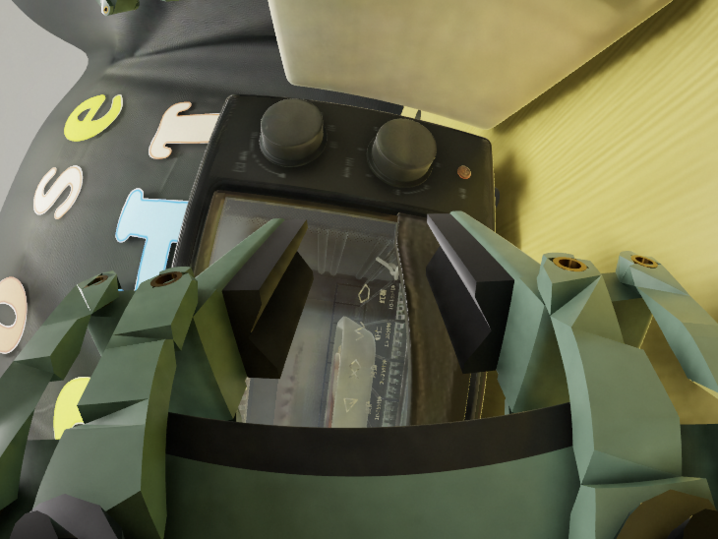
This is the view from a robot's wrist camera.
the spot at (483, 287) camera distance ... 5.3 cm
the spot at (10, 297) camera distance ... 48.7 cm
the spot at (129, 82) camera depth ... 75.7 cm
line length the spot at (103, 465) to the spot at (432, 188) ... 18.0 cm
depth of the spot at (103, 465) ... 1.5 cm
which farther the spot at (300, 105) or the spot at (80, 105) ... the spot at (80, 105)
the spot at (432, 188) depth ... 17.4 cm
